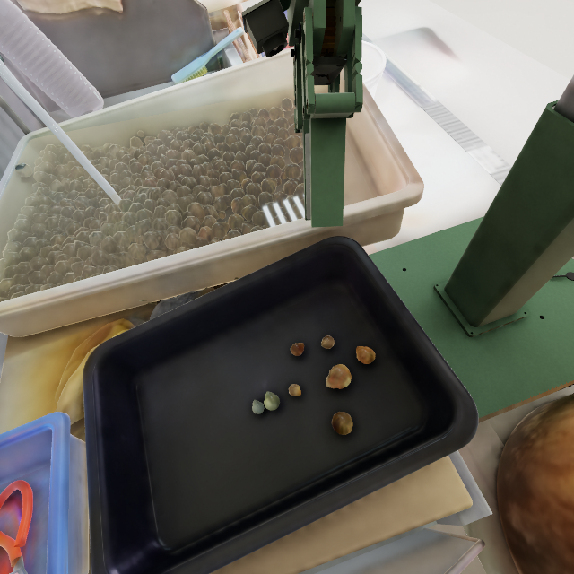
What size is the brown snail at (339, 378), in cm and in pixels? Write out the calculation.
True size: about 2.5 cm
Edge pixels: (339, 364), (339, 389)
Size in pixels = 389 - 364 = 25 px
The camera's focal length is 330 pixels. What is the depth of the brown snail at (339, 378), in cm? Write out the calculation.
Depth = focal length * true size / size in pixels = 330 * 2.5 / 25 = 33.0 cm
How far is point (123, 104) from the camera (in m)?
0.60
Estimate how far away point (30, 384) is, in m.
0.44
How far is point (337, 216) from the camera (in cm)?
24.3
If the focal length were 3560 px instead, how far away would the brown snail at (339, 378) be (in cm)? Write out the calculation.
Depth = focal length * true size / size in pixels = 3560 * 2.5 / 25 = 356.0 cm
